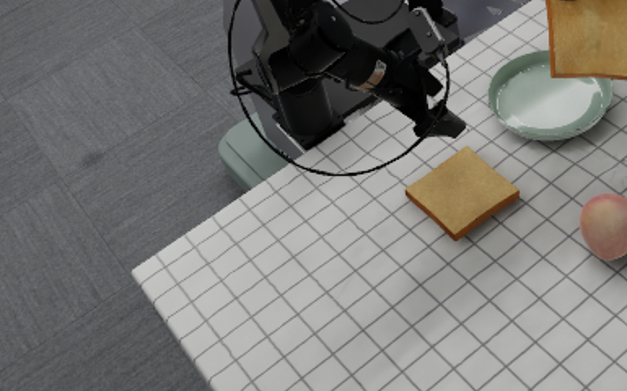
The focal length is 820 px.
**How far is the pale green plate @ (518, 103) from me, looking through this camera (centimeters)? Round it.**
The range from the camera to the pale green plate @ (518, 103) is 122 cm.

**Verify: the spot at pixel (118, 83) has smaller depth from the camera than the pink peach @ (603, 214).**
No.

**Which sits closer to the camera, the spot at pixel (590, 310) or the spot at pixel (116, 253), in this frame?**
Of the spot at pixel (116, 253) and the spot at pixel (590, 310), the one nearer the lens is the spot at pixel (590, 310).

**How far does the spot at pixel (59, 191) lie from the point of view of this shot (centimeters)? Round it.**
From where the picture was taken, the spot at pixel (59, 191) is about 246 cm away.

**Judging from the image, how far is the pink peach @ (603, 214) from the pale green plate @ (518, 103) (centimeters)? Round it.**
The pink peach @ (603, 214) and the pale green plate @ (518, 103) are 29 cm apart.

